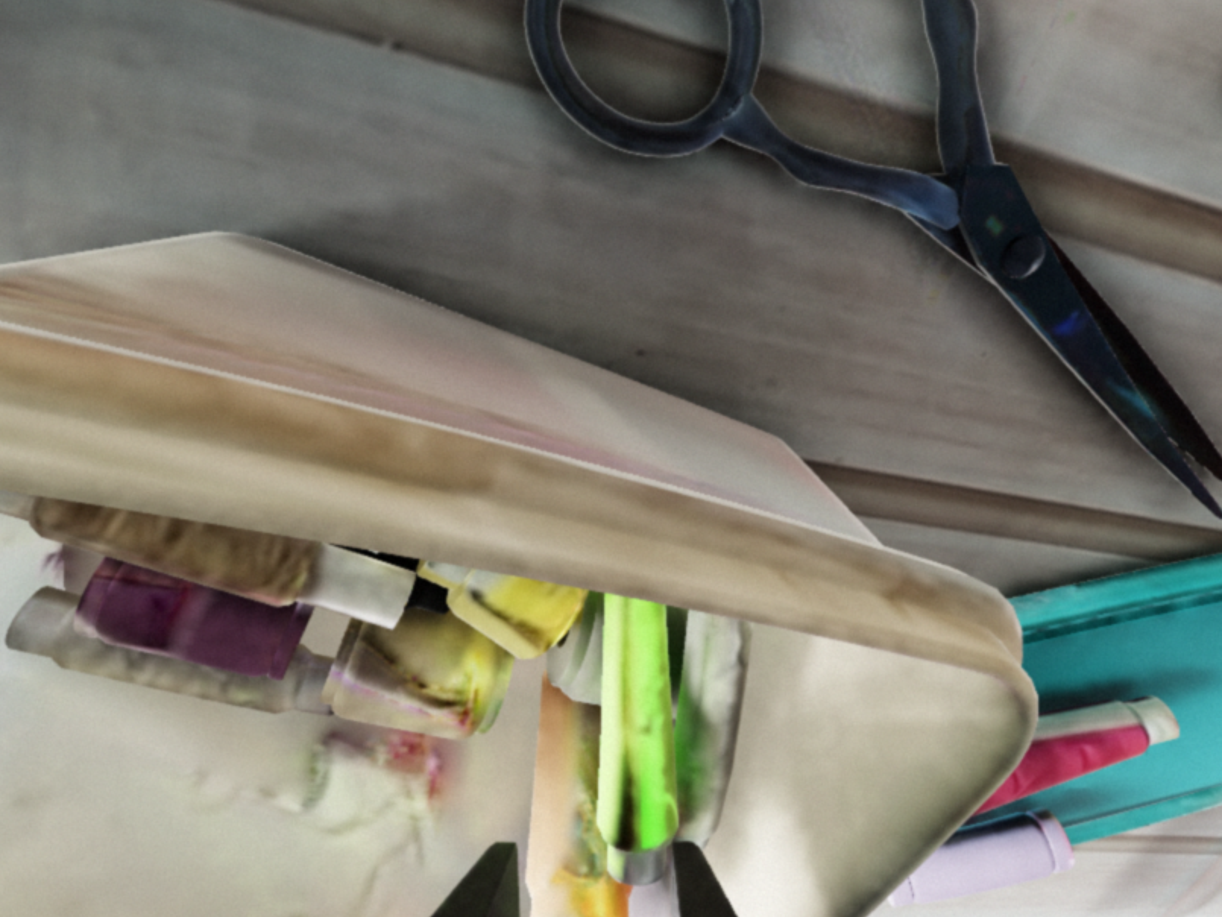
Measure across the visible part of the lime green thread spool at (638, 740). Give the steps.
True span ≈ 1.0 cm
Edges: (601, 740), (673, 740)
Span in the image = 673 - 601 = 72 px
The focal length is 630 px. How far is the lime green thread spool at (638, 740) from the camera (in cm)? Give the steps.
Distance from the camera = focal length × true span / span in the image = 630 × 1.0 / 72 = 8.8 cm
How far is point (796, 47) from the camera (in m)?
0.081
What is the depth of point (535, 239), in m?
0.089
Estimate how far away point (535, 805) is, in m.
0.099
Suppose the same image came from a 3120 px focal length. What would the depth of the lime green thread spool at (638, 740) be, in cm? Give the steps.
Distance from the camera = focal length × true span / span in the image = 3120 × 1.0 / 72 = 43.3 cm
